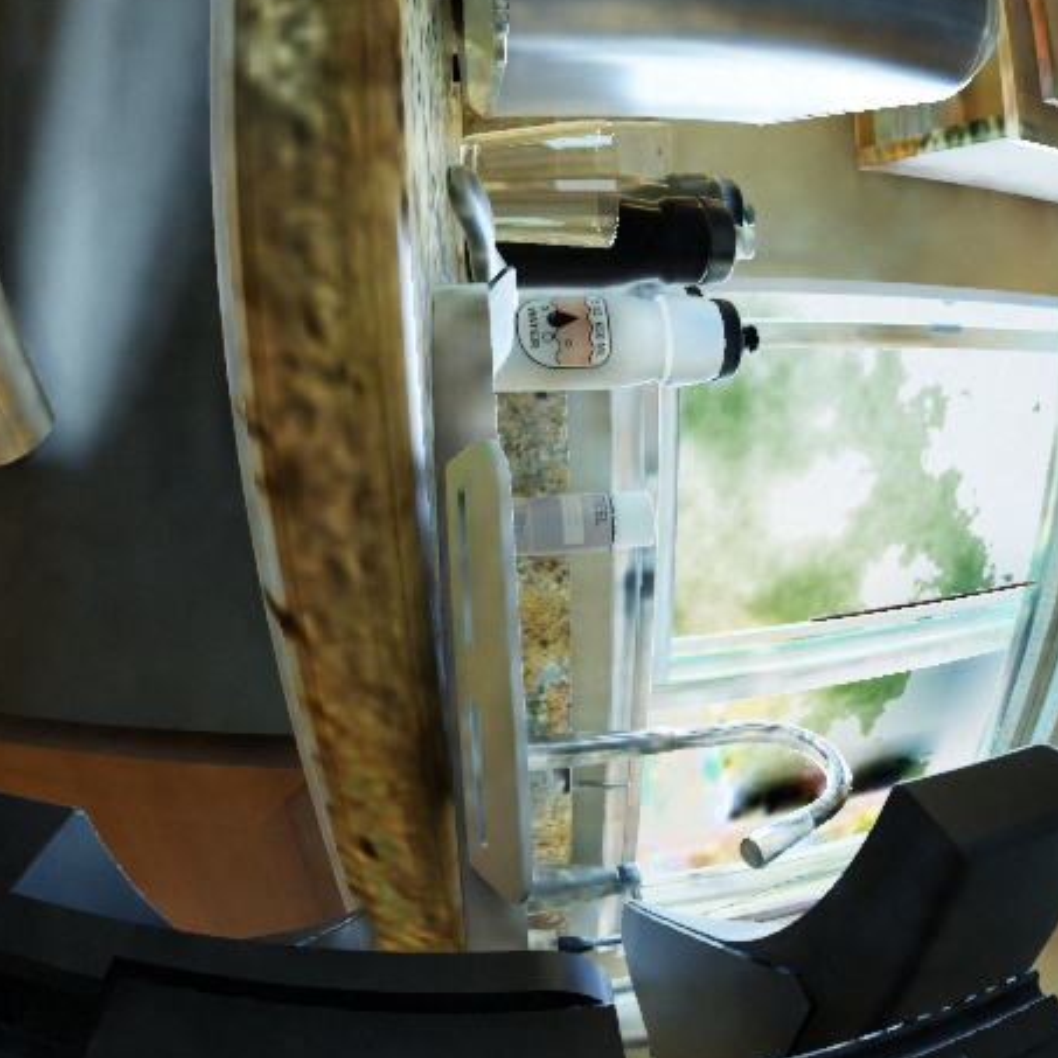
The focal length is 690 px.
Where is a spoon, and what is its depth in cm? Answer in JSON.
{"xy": [461, 199], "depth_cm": 21.9}
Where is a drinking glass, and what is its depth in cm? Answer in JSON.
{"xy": [580, 190], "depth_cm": 36.9}
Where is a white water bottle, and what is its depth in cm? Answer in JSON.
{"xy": [564, 351], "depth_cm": 50.3}
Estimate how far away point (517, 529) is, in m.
0.68
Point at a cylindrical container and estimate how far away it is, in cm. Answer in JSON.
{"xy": [575, 519], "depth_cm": 68.0}
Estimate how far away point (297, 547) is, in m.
0.11
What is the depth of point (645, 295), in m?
0.58
